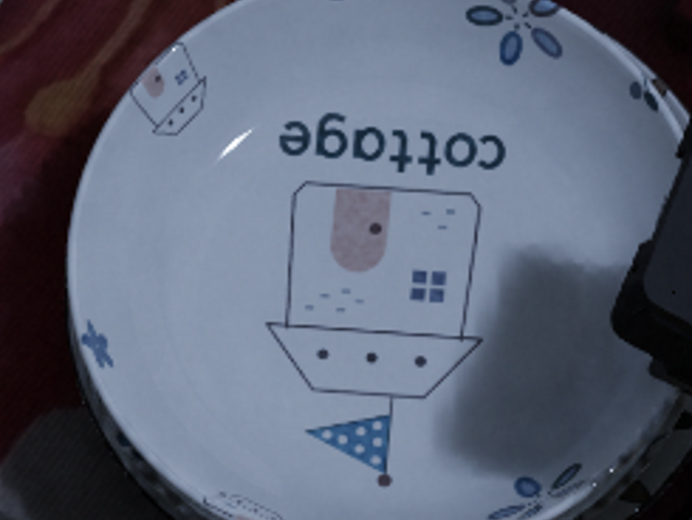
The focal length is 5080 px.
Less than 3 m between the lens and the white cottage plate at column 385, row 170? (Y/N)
Y
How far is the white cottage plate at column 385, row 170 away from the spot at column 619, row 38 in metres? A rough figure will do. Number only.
0.1
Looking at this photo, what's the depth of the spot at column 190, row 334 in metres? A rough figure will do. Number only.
1.5
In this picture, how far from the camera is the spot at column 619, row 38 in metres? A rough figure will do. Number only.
1.5
